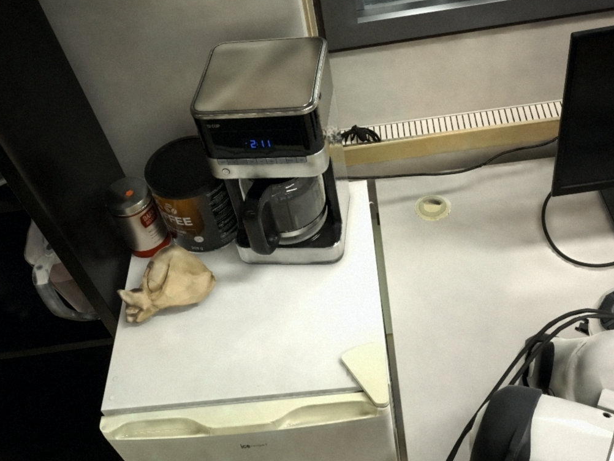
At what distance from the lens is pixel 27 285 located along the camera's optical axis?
4.927 ft

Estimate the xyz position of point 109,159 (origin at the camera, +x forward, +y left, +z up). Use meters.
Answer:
(1.350, 0.395, 0.142)

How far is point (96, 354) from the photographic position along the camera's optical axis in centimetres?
194.0

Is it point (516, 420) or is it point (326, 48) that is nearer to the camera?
point (516, 420)

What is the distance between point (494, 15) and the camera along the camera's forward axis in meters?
1.292

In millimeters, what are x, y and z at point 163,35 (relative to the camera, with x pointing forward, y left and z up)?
(1204, 255, 348)

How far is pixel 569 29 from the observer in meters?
1.331

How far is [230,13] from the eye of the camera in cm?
117.6

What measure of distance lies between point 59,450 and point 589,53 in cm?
174.1

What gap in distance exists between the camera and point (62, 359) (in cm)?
195.3

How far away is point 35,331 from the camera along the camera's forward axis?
4.620 ft

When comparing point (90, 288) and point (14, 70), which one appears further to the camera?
point (90, 288)

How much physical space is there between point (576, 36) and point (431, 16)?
36.5cm

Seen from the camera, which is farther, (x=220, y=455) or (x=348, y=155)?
(x=348, y=155)

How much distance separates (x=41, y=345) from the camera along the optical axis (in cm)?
138.2

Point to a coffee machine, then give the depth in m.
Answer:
(293, 116), 1.004 m

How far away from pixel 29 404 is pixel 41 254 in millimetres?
1059

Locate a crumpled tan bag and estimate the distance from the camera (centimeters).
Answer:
[168, 281], 121.9 centimeters

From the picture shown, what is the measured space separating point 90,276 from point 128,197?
166mm
